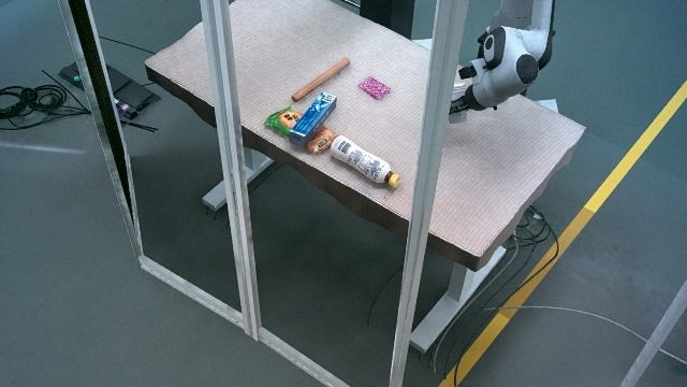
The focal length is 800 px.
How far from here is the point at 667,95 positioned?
3461 millimetres

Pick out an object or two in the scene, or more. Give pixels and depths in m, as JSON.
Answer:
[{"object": "magenta cards", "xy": [381, 89], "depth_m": 2.450}, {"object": "white bottle", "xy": [369, 169], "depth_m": 2.186}, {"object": "blue long box", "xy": [300, 135], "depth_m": 2.243}, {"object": "brown wooden rod", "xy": [307, 89], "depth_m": 2.421}]

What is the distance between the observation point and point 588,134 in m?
3.30

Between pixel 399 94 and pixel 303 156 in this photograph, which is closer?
pixel 303 156

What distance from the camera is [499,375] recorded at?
8.507ft

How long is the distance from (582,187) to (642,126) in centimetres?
46.3

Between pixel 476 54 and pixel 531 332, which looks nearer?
pixel 531 332

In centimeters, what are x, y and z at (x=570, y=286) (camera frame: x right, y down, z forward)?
(79.6, 32.6, 281.9)

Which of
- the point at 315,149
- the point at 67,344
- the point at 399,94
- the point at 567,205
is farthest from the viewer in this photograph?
the point at 567,205

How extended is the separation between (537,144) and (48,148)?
1925 millimetres

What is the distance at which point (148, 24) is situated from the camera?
3688mm

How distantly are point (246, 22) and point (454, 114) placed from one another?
0.84m

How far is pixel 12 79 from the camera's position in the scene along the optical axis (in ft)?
11.26

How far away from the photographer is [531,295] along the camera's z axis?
2793 millimetres

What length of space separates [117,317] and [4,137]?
1.02m

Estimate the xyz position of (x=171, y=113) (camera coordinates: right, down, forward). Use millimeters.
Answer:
(-712, -330, 3322)

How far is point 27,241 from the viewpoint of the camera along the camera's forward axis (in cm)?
289.1

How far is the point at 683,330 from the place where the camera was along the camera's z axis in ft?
8.91
